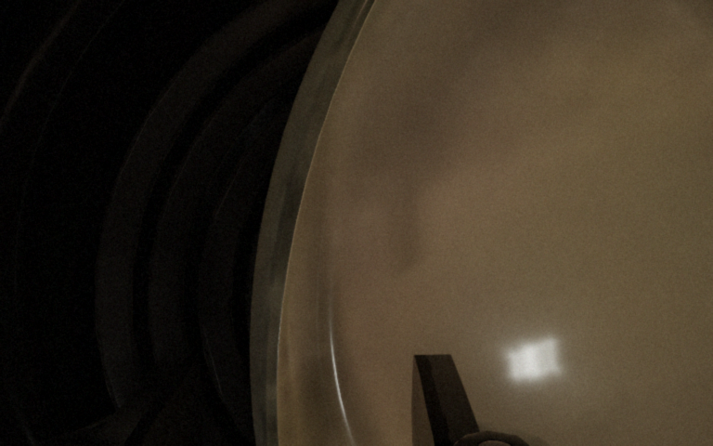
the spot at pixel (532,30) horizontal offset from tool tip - Right 5.6 cm.
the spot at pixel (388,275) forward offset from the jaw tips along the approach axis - 3.6 cm.
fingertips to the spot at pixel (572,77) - Right 6.9 cm, up 6.8 cm, forward 5.4 cm.
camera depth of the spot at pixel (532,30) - 16.8 cm.
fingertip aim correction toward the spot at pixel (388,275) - Right 1.8 cm, up 1.7 cm.
